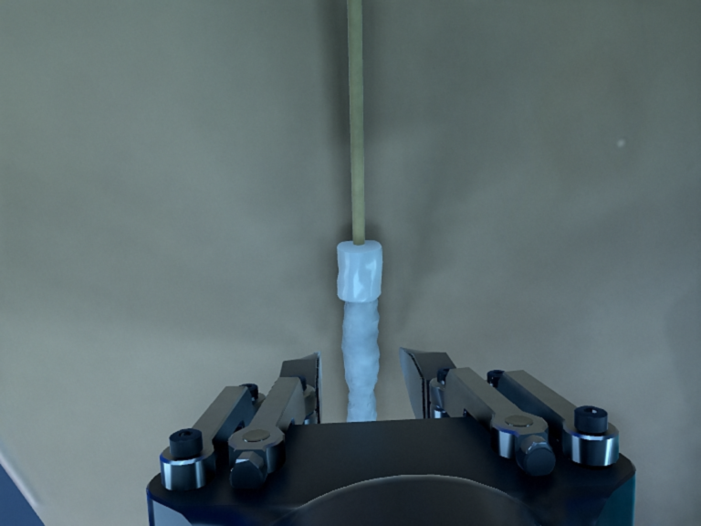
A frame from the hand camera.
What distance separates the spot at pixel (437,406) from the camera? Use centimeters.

Around 16.4 centimeters.

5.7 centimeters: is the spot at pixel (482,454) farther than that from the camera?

yes

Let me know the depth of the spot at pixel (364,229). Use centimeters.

Depth: 22.3 centimeters.

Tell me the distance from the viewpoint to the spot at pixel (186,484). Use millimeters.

Maybe 111 millimeters.

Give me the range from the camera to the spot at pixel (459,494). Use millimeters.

Depth: 85 millimeters.

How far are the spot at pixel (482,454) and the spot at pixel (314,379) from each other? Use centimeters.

Somewhere around 6.6 centimeters.

